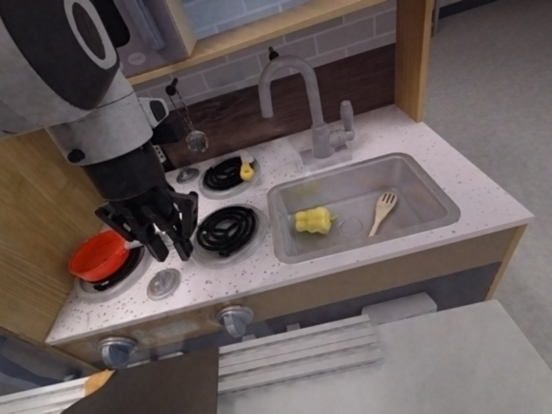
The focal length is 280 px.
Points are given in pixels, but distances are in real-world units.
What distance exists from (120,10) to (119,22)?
1.7cm

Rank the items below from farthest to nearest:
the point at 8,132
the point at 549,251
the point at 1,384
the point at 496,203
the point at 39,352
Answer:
the point at 549,251 → the point at 1,384 → the point at 39,352 → the point at 496,203 → the point at 8,132

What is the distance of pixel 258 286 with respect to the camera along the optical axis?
381mm

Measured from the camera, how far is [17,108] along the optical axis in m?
0.164

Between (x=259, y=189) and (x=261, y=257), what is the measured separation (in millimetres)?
163

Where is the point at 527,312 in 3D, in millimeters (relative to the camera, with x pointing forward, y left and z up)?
(798, -721, -304)

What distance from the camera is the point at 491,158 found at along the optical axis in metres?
1.266

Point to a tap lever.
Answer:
(347, 119)

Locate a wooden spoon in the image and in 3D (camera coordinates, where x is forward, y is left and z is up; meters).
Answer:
[384, 207], at (0.503, -0.194, -0.002)

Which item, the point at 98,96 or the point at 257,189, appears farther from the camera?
the point at 257,189

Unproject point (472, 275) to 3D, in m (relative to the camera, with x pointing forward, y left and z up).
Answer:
(0.432, -0.304, -0.107)

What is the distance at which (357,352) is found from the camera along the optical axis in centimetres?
24.5

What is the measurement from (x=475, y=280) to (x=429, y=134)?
267 mm

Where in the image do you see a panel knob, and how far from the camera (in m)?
[111,359], 0.417 m

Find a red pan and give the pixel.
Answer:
[83, 264]

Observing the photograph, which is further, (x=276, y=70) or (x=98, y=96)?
(x=276, y=70)

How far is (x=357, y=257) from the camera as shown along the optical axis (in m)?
0.373

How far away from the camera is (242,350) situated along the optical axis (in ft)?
0.894

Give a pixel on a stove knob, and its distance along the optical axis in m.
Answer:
(165, 280), 0.418 m

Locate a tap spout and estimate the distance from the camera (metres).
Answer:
[318,119], 0.489 metres

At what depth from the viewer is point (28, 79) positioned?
154 millimetres

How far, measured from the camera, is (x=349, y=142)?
22.51 inches

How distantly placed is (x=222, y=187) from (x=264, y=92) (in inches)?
7.63
